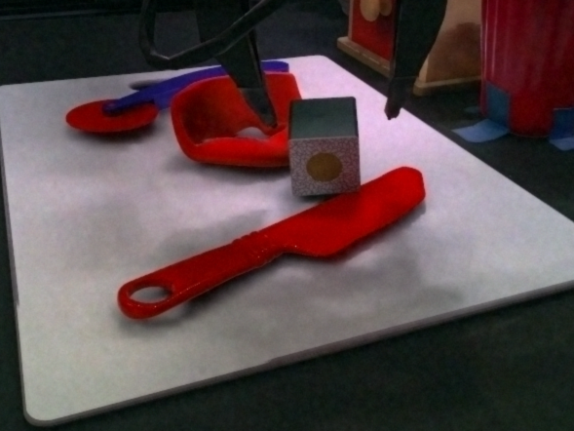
<question>Kindly provide the distance between the red utensil at (220,263) and the sushi slice at (325,155). (Unit: mm) Digits only.</question>
<answer>88</answer>
<question>Tell me the distance between the camera and the sushi slice at (325,155). (Unit: mm) Digits only.</question>
<answer>355</answer>
<question>Depth-wise, which is further back, the spot at (150,210) or the red utensil at (220,263)?</question>
<answer>spot at (150,210)</answer>
<question>Is the spot at (166,341) more than 650mm from where the picture was taken?</question>
<answer>Nope</answer>
<question>How distant is the spot at (166,341) from the spot at (487,173) (mm)? Digits only.</question>
<answer>229</answer>
<question>How far from the camera would you say the spot at (487,173) is (mm)? Digits only.</question>
<answer>411</answer>
<question>Checking: how far is the spot at (393,398) from the spot at (249,92) (mm)? Digits only.</question>
<answer>166</answer>
